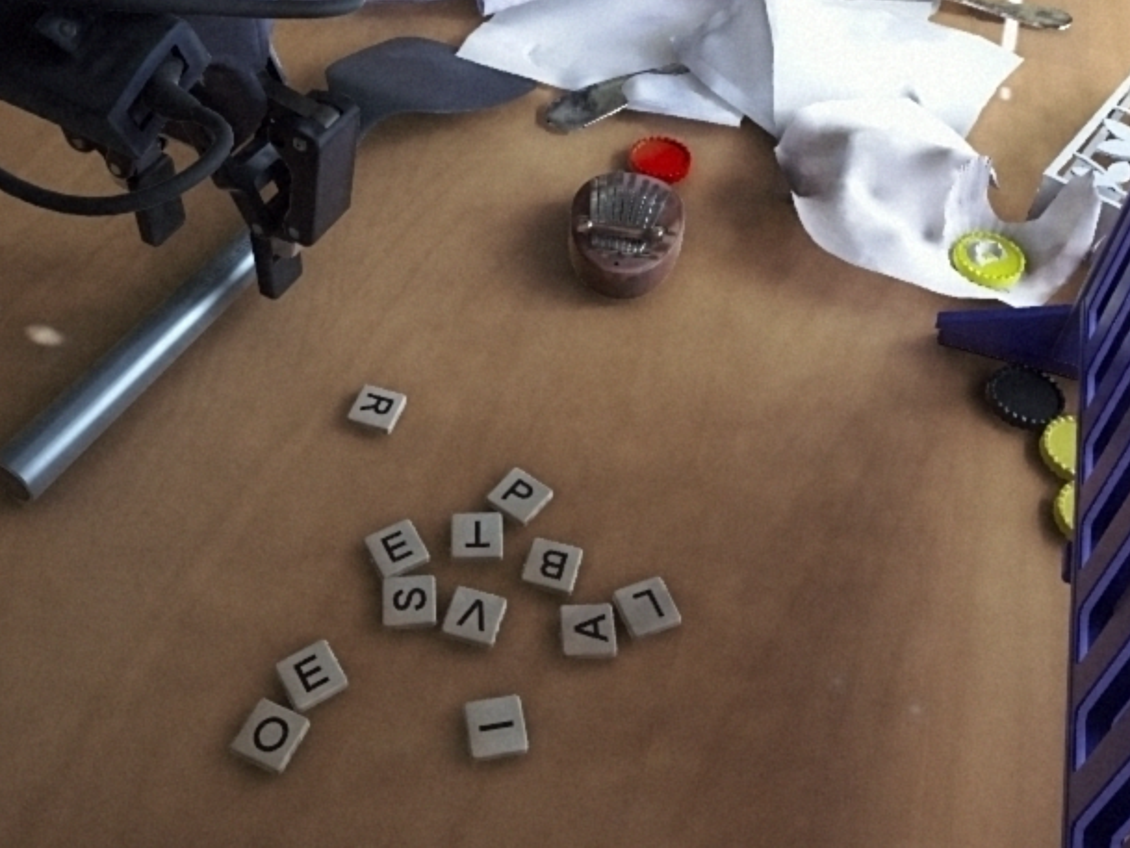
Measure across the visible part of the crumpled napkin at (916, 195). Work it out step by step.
True size ≈ 15.2 cm
Edges: (779, 142), (1087, 261)
Apparent size = √((1087 - 779)² + (261 - 142)²) = 330 px
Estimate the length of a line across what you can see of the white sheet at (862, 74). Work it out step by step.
True size ≈ 16.7 cm
Edges: (679, 35), (986, 101)
Apparent size = √((986 - 679)² + (101 - 35)²) = 314 px
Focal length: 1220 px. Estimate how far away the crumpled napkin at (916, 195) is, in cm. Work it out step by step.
Depth = focal length × true size / apparent size = 1220 × 15.2 / 330 = 56.2 cm
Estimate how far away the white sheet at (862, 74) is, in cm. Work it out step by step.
Depth = focal length × true size / apparent size = 1220 × 16.7 / 314 = 64.9 cm
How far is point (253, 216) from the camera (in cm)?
47.0
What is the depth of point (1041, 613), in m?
0.439
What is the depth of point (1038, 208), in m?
0.572
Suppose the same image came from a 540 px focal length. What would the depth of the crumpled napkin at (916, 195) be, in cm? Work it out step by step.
Depth = focal length × true size / apparent size = 540 × 15.2 / 330 = 24.9 cm
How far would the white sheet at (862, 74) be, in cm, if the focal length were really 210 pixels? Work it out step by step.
Depth = focal length × true size / apparent size = 210 × 16.7 / 314 = 11.2 cm
